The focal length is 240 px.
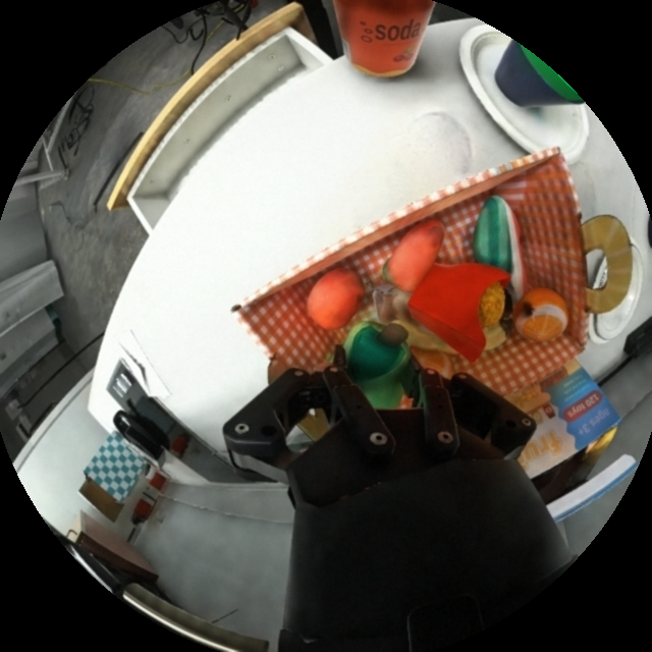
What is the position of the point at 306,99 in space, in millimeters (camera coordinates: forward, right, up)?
(149, -19, 214)

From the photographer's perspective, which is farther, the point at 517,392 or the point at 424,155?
the point at 517,392

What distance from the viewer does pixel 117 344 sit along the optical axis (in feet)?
1.192

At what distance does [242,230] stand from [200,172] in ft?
0.296

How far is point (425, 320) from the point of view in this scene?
0.569 feet

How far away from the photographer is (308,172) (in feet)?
0.620

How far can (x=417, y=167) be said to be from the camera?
0.560ft

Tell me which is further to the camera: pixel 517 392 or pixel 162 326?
pixel 162 326

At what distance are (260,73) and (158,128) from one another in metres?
0.175

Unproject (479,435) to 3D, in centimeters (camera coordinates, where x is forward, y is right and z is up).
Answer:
(9.7, 8.1, -5.8)

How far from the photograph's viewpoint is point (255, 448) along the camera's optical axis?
0.073 metres

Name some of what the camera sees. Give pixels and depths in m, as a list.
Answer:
- watermelon slice (503, 225): 0.132 m
- red toy fruit (328, 303): 0.187 m
- white paper (141, 366): 0.379 m
- pinkish-red toy fruit (419, 257): 0.162 m
- toy orange (545, 324): 0.138 m

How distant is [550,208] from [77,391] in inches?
70.32

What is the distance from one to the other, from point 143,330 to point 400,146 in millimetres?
458

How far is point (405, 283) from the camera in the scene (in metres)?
0.179

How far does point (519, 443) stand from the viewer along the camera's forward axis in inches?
2.79

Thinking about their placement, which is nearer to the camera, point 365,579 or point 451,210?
point 365,579

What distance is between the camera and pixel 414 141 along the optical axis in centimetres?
15.8
